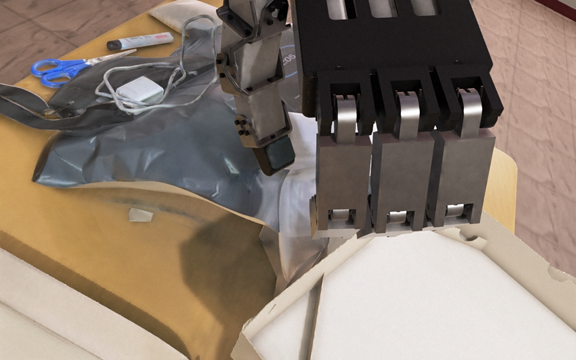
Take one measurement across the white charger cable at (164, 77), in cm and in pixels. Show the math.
Physical size: about 15.2 cm
Opposite edges: (118, 107), (215, 46)
Size in the image = sqrt((215 - 118)^2 + (107 - 46)^2) = 115 px
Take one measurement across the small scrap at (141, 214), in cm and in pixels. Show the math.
Physical size: about 2.8 cm
Opposite edges: (128, 213), (152, 215)
Size in the image = sqrt((152 - 128)^2 + (215 - 213)^2) = 24 px
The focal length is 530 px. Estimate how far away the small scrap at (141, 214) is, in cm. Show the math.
Depth = focal length * physical size / size in the image = 530 * 2.8 / 24 = 61.8 cm
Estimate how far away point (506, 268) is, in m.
0.610
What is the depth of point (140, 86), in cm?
69.5
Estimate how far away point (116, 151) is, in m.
0.612
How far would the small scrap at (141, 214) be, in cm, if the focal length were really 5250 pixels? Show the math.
Depth = focal length * physical size / size in the image = 5250 * 2.8 / 24 = 612.5 cm
